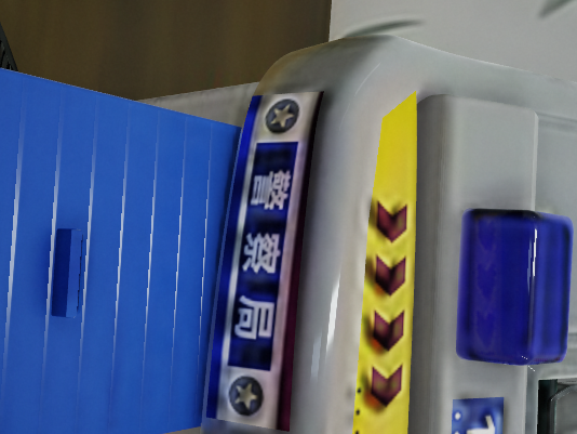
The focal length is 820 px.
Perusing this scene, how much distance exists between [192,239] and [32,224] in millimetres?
33

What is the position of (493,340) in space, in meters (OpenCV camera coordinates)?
(0.037, 0.023, 0.150)

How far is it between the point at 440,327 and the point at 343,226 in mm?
30

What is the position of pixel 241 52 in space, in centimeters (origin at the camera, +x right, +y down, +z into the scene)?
(-1.8, -6.1, 30.7)

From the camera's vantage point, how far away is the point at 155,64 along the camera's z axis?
27.6 cm

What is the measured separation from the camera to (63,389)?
0.404 ft

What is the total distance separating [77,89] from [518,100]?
9.3 centimetres

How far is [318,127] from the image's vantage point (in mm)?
145

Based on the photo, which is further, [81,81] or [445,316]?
[81,81]

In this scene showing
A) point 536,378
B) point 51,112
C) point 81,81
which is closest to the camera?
point 51,112

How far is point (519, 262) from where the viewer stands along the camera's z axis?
147mm

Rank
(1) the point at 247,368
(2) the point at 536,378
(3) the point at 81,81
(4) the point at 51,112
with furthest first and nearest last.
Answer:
(3) the point at 81,81 → (2) the point at 536,378 → (1) the point at 247,368 → (4) the point at 51,112

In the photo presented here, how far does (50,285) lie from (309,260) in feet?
0.140

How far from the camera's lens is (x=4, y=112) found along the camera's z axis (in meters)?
0.115

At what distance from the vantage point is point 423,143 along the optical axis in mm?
158

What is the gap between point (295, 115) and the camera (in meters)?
0.147

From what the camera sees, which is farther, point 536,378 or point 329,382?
point 536,378

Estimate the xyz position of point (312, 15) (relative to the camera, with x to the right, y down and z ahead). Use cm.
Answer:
(1.0, -8.3, 33.8)

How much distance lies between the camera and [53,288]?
0.121m

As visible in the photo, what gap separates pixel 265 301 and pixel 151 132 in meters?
0.034

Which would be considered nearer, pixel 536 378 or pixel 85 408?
pixel 85 408

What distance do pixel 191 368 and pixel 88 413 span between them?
23 mm

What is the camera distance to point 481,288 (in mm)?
152
